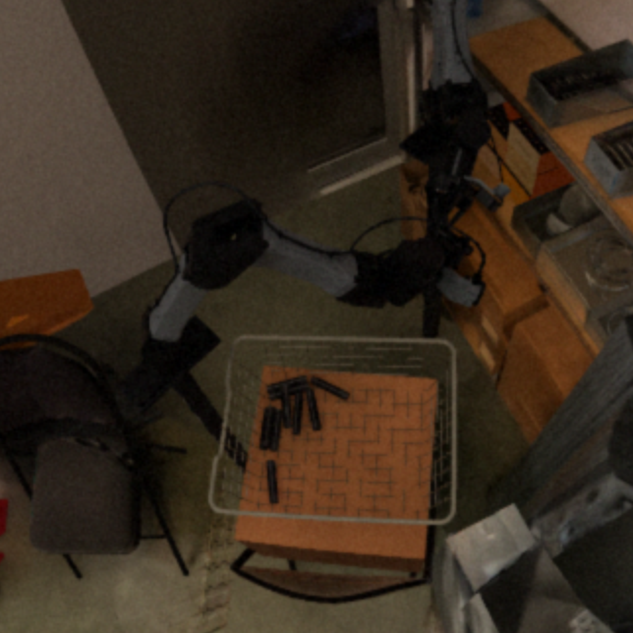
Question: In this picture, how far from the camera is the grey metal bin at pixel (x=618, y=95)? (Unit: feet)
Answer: 4.6

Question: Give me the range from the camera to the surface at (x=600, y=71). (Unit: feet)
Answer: 4.9

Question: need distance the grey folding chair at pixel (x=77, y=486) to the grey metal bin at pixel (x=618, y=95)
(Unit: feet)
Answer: 5.9

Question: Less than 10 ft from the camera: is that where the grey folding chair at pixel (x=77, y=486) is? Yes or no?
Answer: Yes

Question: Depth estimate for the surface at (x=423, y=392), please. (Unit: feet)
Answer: 5.0

